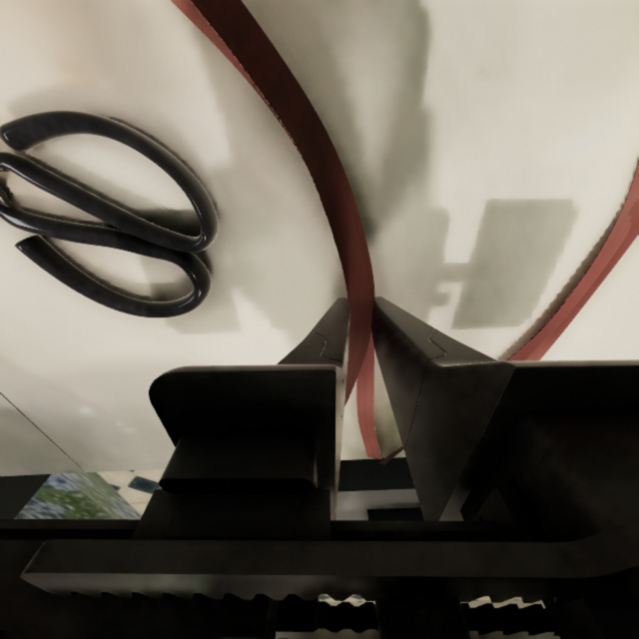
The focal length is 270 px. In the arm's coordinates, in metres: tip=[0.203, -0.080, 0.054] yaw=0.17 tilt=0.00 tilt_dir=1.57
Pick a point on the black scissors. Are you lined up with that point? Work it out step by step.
Black scissors: at (16, 133)
Going straight down, the gripper lands at: (350, 284)
Gap right in the image ≈ -0.122 m
Gap up in the image ≈ 0.066 m
Image right, in the arm's axes = (cos(yaw), sin(yaw)) = (cos(0.17), sin(0.17)) = (0.986, 0.169)
Image up, in the arm's axes = (-sin(yaw), cos(yaw)) = (-0.169, 0.986)
Move = gap right * image right + gap up * image up = -0.122 * (0.986, 0.169) + 0.066 * (-0.169, 0.986) = (-0.131, 0.044) m
Target = tip + move = (0.203, -0.080) + (-0.131, 0.044) = (0.072, -0.036) m
Distance to move = sqrt((-0.131)^2 + 0.044^2) = 0.138 m
Lined up (within 0.02 m)? 0.138 >= 0.02, so no
